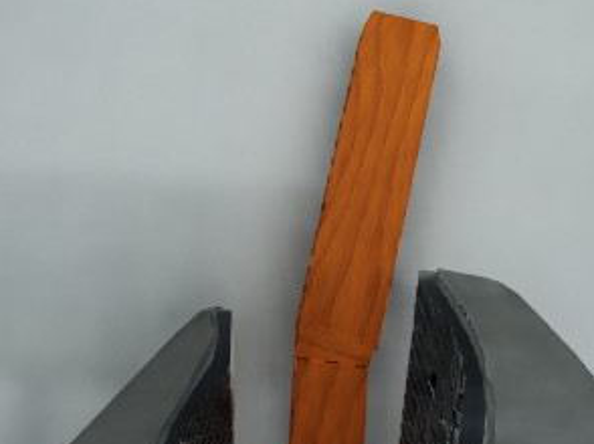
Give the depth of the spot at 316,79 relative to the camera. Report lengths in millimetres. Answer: ~156 mm
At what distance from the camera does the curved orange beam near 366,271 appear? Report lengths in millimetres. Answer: ~142 mm
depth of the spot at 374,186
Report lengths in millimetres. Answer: ~143 mm
